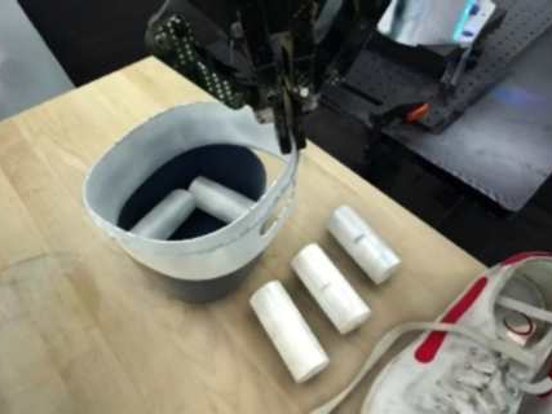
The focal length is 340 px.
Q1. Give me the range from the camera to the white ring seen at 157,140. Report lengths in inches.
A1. 10.9 inches, roughly.

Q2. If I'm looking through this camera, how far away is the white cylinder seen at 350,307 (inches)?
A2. The camera is 11.5 inches from the white cylinder seen at 350,307.

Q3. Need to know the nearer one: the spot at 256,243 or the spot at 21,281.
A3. The closer one is the spot at 256,243.

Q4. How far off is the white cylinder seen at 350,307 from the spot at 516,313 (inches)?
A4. They're about 5.9 inches apart.

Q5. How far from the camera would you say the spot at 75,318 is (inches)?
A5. The spot at 75,318 sits about 12.7 inches away.

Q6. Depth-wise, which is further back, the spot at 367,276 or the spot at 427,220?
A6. The farther one is the spot at 427,220.

